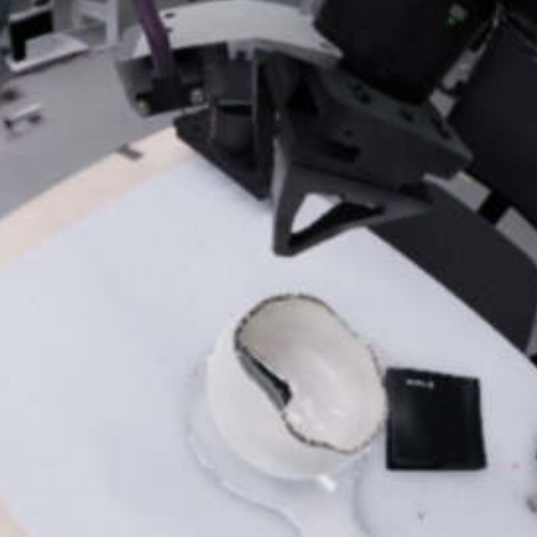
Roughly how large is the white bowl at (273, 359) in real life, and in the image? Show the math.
Actual size ≈ 12.3 cm
Edge pixels: (228, 323), (360, 455)
Size in the image = sqrt((360 - 228)^2 + (455 - 323)^2) = 187 px
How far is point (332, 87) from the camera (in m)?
0.10
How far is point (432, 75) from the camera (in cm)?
10.9
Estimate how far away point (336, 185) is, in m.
0.12
